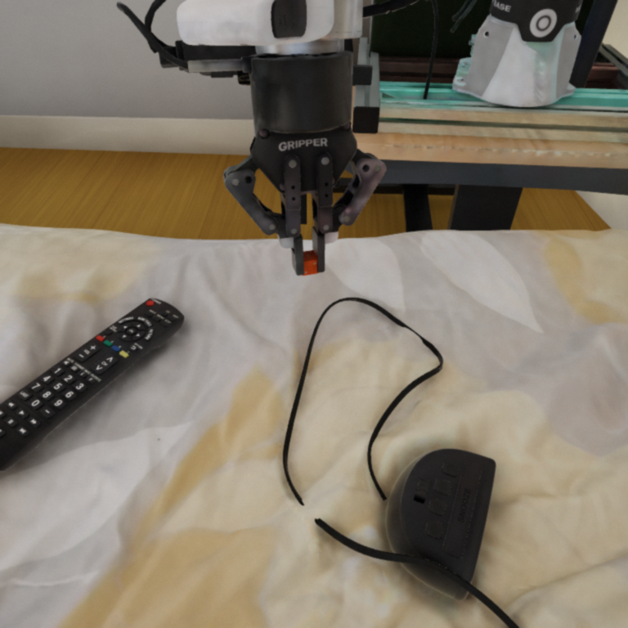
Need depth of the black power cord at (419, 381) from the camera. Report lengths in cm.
41.6
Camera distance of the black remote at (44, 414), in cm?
38.2
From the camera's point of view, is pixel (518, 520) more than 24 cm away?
Yes.
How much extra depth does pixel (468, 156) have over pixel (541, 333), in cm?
23.7
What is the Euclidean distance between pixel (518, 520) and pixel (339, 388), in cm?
17.8
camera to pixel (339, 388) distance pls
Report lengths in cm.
44.6
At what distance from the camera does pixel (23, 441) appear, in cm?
36.7
